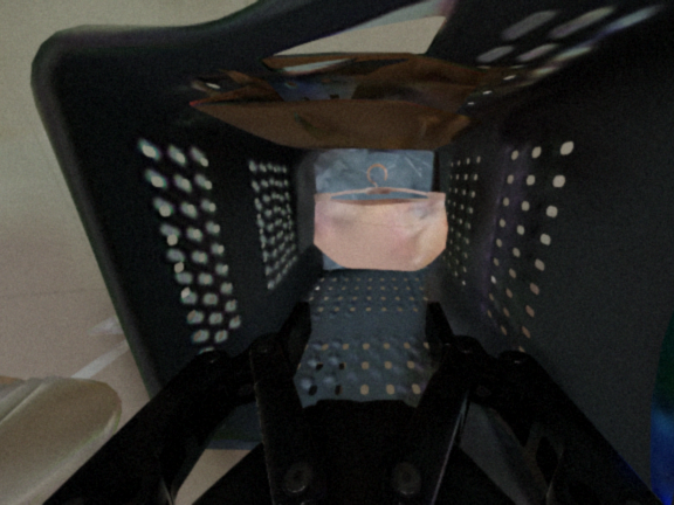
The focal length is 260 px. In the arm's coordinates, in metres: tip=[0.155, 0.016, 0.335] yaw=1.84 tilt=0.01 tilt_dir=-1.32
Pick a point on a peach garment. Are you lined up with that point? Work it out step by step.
Peach garment: pixel (344, 239)
Where the gripper would land: (375, 206)
Error right in the image ≈ -0.071 m
Error up in the image ≈ -0.077 m
Image right, in the arm's axes = (cos(yaw), sin(yaw)) = (cos(1.84), sin(1.84)) = (-0.266, 0.964)
Image up, in the arm's axes = (-sin(yaw), cos(yaw)) = (-0.964, -0.266)
Move = error right × image right + error up × image up = -0.071 × (-0.266, 0.964) + (-0.077) × (-0.964, -0.266) = (0.093, -0.048) m
Target = tip + move = (0.155, 0.016) + (0.093, -0.048) = (0.248, -0.032) m
Length of the move = √(0.093² + (-0.048)²) = 0.105 m
Lined up (within 0.02 m)? 0.105 ≥ 0.02, so no
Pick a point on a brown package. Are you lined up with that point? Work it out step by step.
Brown package: pixel (413, 90)
Where the gripper would land: (375, 206)
Error right in the image ≈ 0.040 m
Error up in the image ≈ 0.151 m
Image right, in the arm's axes = (cos(yaw), sin(yaw)) = (cos(1.84), sin(1.84)) = (-0.266, 0.964)
Image up, in the arm's axes = (-sin(yaw), cos(yaw)) = (-0.964, -0.266)
Move = error right × image right + error up × image up = 0.040 × (-0.266, 0.964) + 0.151 × (-0.964, -0.266) = (-0.156, -0.002) m
Target = tip + move = (0.155, 0.016) + (-0.156, -0.002) = (-0.001, 0.014) m
Length of the move = √((-0.156)² + (-0.002)²) = 0.156 m
Lined up (within 0.02 m)? 0.156 ≥ 0.02, so no
